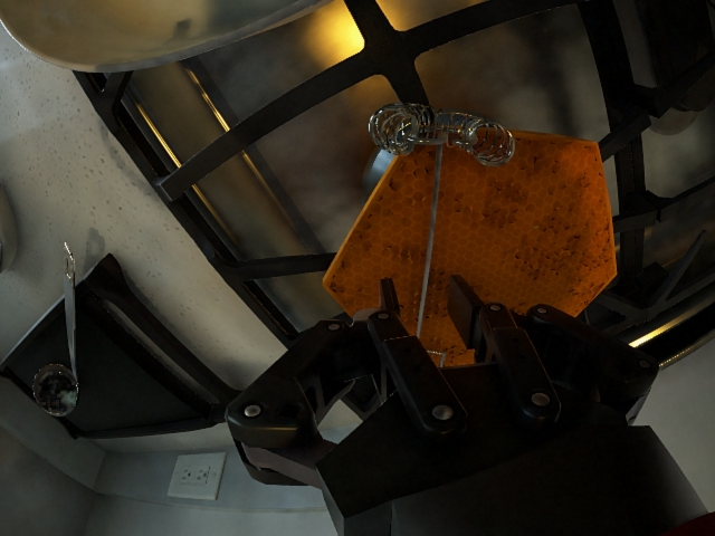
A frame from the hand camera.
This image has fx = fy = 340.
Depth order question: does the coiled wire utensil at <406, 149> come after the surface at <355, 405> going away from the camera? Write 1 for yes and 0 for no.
0
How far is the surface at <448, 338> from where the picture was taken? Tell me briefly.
It's 215 millimetres away.
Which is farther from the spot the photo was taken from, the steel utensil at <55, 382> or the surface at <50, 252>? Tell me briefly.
That would be the steel utensil at <55, 382>.
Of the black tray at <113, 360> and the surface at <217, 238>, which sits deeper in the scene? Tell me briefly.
The black tray at <113, 360> lies farther out.
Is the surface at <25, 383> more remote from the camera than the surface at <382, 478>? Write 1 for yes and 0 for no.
1
